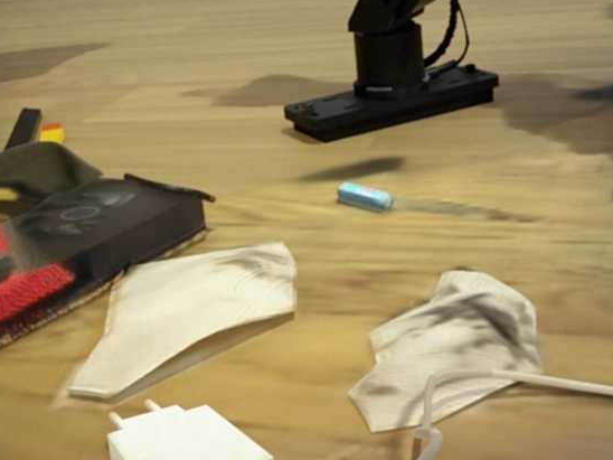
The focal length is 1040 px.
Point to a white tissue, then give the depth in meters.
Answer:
[143, 299], 0.614 meters

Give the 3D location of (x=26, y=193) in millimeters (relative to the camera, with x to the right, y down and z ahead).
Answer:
(-206, -27, 758)

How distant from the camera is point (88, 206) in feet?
2.376

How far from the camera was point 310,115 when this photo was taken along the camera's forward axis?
36.82 inches

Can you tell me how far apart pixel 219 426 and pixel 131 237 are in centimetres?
25.0

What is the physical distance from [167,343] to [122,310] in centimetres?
6.5

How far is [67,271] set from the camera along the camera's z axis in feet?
2.084

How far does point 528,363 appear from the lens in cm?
52.6

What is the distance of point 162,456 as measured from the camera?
1.424 feet

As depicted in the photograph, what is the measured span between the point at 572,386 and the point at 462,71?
56.9 cm

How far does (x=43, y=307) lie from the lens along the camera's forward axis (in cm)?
62.4

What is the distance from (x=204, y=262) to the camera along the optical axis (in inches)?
25.34

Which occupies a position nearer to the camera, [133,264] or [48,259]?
[48,259]

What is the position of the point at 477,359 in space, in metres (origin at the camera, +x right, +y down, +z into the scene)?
(0.084, 0.064, 0.525)

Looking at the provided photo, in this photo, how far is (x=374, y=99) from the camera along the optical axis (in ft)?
3.148

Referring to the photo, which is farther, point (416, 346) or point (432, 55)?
point (432, 55)

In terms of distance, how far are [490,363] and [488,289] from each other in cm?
8.4

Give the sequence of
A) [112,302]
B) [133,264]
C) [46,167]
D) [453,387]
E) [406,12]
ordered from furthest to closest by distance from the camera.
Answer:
[406,12]
[46,167]
[133,264]
[112,302]
[453,387]
